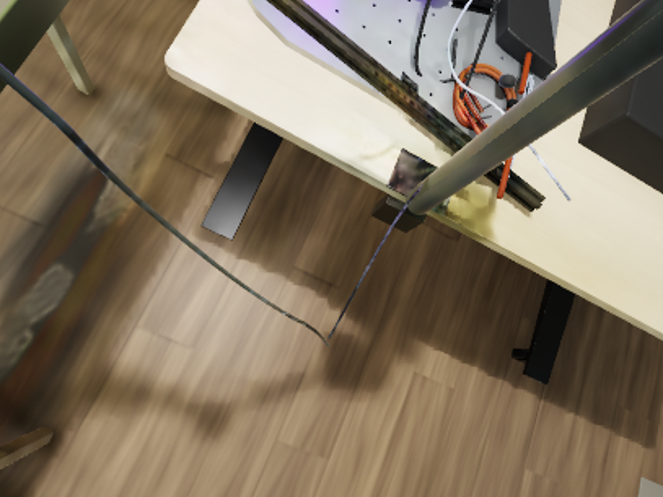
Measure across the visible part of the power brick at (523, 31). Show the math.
Actual size ≈ 8.4 cm
Opposite edges: (495, 36), (552, 28)
Apparent size = √((552 - 495)² + (36 - 28)²) = 58 px
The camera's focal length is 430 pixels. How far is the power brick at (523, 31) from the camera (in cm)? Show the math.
Distance = focal length · actual size / apparent size = 430 · 8.4 / 58 = 62.3 cm
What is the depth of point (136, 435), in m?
1.052
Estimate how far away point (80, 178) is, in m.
1.121
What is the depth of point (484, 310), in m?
1.399
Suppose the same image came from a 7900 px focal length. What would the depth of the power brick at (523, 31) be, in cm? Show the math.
Distance = focal length · actual size / apparent size = 7900 · 8.4 / 58 = 1144.1 cm
